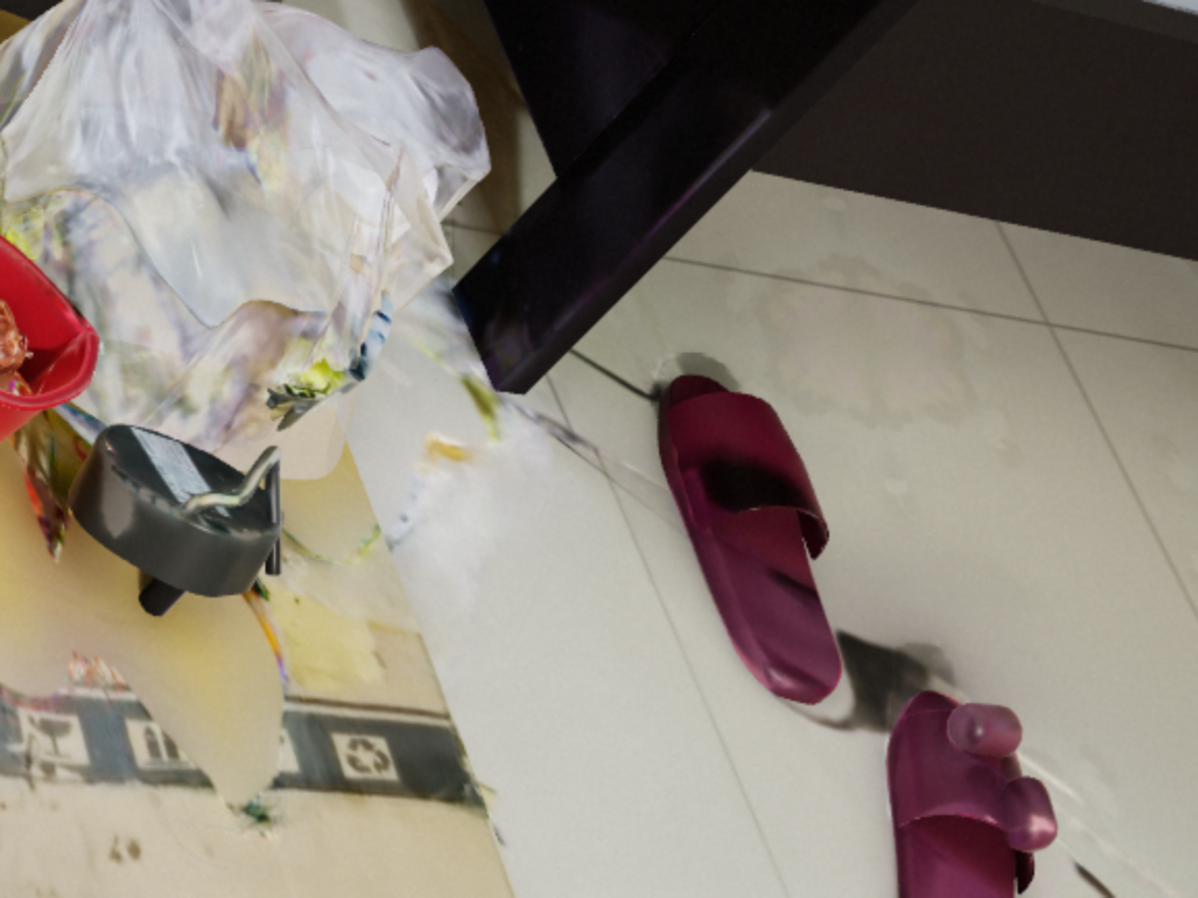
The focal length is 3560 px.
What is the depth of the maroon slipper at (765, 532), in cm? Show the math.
Physical size ~ 9.1 cm
Edge pixels: (698, 559), (822, 510)
Apparent size = sqrt((822 - 698)**2 + (559 - 510)**2) = 133 px
Depth = focal length * physical size / apparent size = 3560 * 9.1 / 133 = 243.6 cm
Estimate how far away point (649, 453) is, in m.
2.434
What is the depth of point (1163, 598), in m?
2.689
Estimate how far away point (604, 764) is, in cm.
220.7
